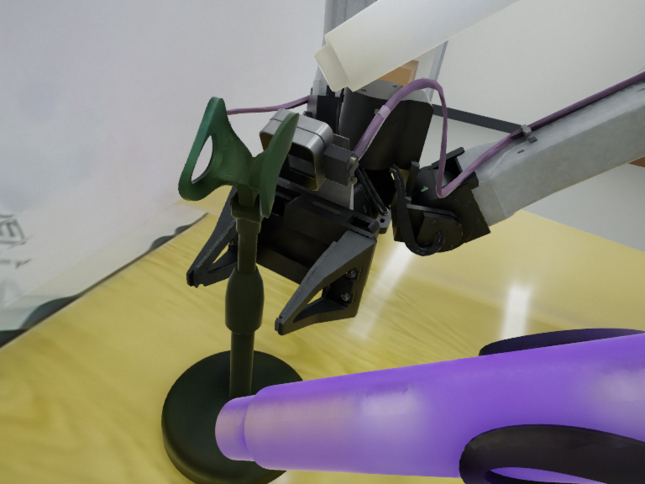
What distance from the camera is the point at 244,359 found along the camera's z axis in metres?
0.29

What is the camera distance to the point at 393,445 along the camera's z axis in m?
0.13

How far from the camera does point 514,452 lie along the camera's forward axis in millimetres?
103

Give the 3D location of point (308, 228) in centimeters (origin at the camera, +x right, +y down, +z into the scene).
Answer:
(-1.0, -0.9, 30.5)

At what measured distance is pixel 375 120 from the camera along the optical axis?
28.1 centimetres

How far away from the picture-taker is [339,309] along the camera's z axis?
0.30 meters

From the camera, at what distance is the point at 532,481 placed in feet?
0.36

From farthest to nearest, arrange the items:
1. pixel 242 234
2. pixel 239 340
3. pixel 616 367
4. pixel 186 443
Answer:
pixel 186 443 → pixel 239 340 → pixel 242 234 → pixel 616 367

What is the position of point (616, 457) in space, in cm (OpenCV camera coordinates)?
(6.3, 4.6, 9.2)

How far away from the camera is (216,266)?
298 mm

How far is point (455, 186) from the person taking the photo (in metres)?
0.34

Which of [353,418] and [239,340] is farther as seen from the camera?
[239,340]

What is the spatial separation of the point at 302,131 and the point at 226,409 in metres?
0.16

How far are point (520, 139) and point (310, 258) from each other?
0.661 ft

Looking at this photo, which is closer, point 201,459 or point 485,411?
point 485,411

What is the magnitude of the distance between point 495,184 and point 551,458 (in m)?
0.28

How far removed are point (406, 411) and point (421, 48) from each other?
14.6 centimetres
